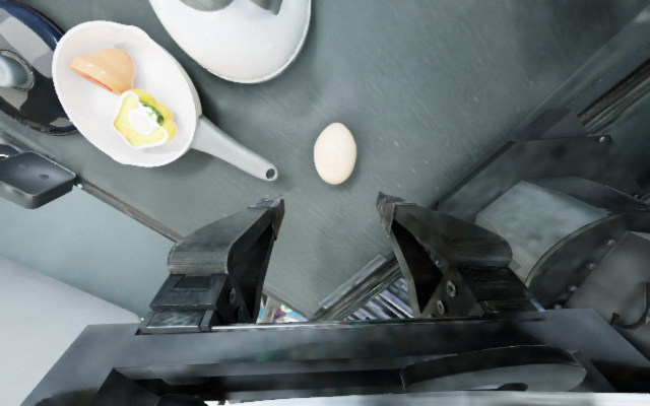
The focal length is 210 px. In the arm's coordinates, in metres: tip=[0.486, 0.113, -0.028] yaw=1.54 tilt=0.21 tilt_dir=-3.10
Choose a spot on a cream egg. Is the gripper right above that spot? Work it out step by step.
Cream egg: pixel (330, 143)
Spot straight below the gripper: (327, 170)
Gap right in the image ≈ 0.002 m
Gap up in the image ≈ 0.026 m
Image right, in the arm's axes = (cos(yaw), sin(yaw)) = (cos(1.54), sin(1.54)) = (0.031, 1.000)
Image up, in the arm's axes = (-sin(yaw), cos(yaw)) = (-1.000, 0.031)
Move = gap right · image right + gap up · image up = 0.002 · (0.031, 1.000) + 0.026 · (-1.000, 0.031) = (-0.026, 0.003) m
Target = tip + move = (0.486, 0.113) + (-0.026, 0.003) = (0.460, 0.116) m
Distance to move = √((-0.026)² + 0.003²) = 0.026 m
Lined up (within 0.02 m)? 0.026 ≥ 0.02, so no
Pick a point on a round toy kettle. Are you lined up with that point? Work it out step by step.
Round toy kettle: pixel (253, 37)
Spot straight below the gripper: (327, 170)
Gap right in the image ≈ -0.055 m
Gap up in the image ≈ 0.102 m
Image right, in the arm's axes = (cos(yaw), sin(yaw)) = (cos(1.54), sin(1.54)) = (0.031, 1.000)
Image up, in the arm's axes = (-sin(yaw), cos(yaw)) = (-1.000, 0.031)
Move = gap right · image right + gap up · image up = -0.055 · (0.031, 1.000) + 0.102 · (-1.000, 0.031) = (-0.104, -0.052) m
Target = tip + move = (0.486, 0.113) + (-0.104, -0.052) = (0.382, 0.061) m
Distance to move = √((-0.104)² + (-0.052)²) = 0.116 m
Lined up (within 0.02 m)? 0.116 ≥ 0.02, so no
